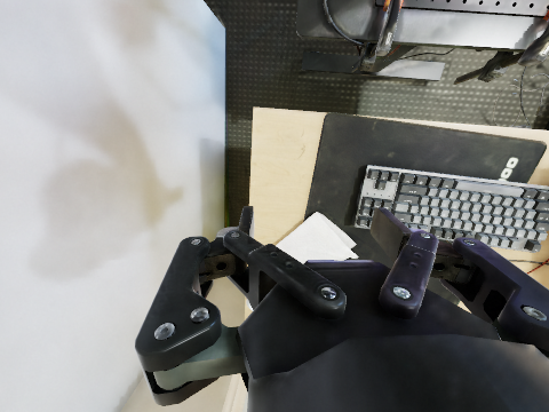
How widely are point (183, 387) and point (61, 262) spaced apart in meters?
0.55

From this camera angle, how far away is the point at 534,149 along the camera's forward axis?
0.40 metres

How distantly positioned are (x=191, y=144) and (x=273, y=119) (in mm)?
545

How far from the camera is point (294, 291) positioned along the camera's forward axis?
0.255 ft

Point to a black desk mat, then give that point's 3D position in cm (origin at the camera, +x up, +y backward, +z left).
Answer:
(384, 142), at (12.6, -43.6, -21.7)

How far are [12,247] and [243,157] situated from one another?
101.2 cm

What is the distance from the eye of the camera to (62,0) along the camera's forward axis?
1.290 feet

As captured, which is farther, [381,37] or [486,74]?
[486,74]

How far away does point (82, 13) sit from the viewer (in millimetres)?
429

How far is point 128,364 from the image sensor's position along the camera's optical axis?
0.67 meters

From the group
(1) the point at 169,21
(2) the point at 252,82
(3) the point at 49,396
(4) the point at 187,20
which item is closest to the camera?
(3) the point at 49,396

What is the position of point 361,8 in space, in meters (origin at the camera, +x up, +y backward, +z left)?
(0.351, -0.393, -0.155)

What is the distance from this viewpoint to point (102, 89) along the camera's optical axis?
1.595 feet

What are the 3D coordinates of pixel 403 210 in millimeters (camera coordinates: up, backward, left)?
(-7, -444, -258)

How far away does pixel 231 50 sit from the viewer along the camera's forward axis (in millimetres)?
1096

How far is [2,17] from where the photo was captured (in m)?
0.32

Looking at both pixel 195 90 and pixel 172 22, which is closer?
pixel 172 22

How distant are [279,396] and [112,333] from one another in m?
0.76
